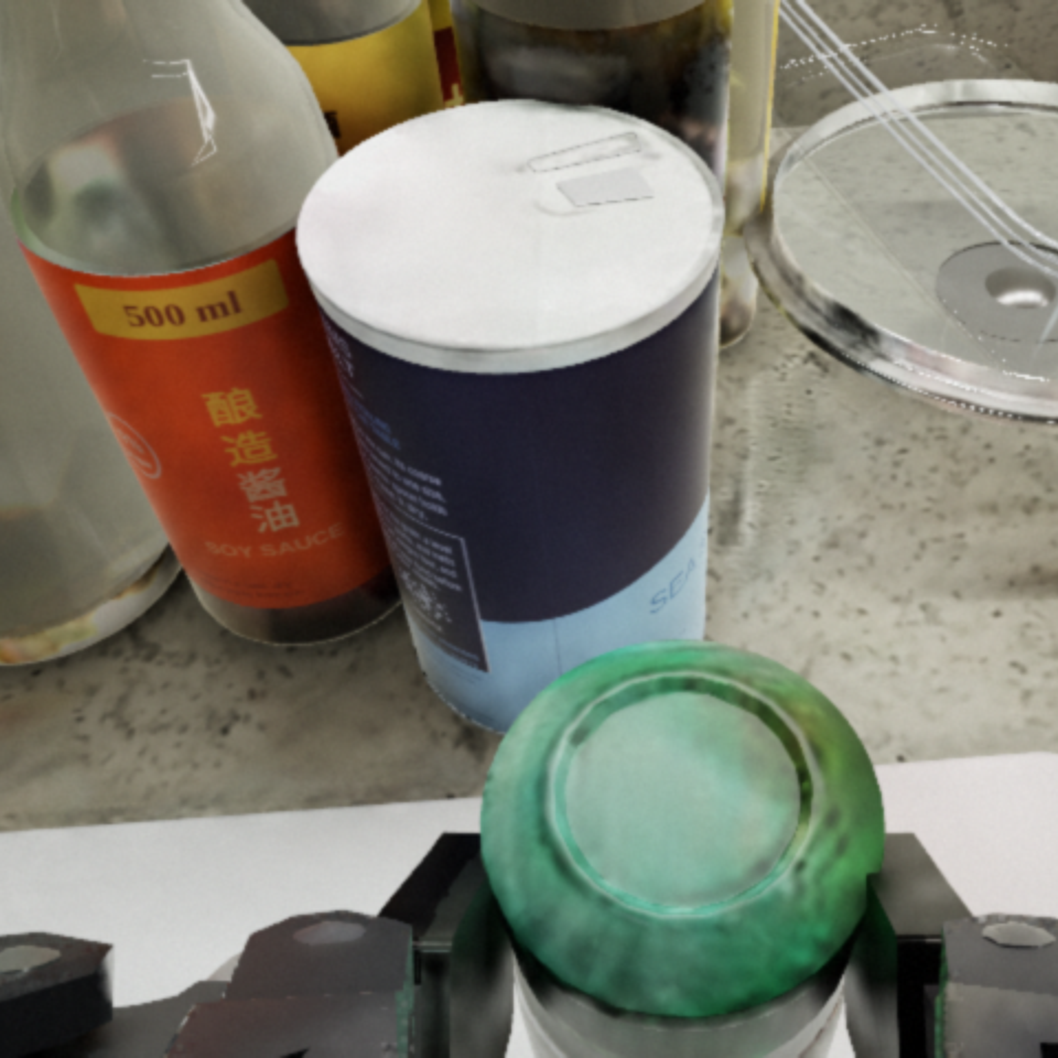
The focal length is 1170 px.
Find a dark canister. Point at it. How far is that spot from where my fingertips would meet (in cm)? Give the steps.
Where the fingertips would meet: at (680, 918), depth ≈ 12.9 cm
Dark canister: at (558, 289), depth ≈ 22.2 cm
Forward = object depth - fingertip depth = 22.2 - 12.9 = 9.3 cm
Right of the fingertips ≈ -2.4 cm
Down from the fingertips ≈ -8.9 cm
Straight-line distance = √(forward² + right² + down²) = √(9.3² + (-2.4)² + (-8.9)²) = 13.1 cm
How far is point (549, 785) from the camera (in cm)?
11.2
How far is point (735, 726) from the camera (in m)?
0.118
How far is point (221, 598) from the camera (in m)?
0.319
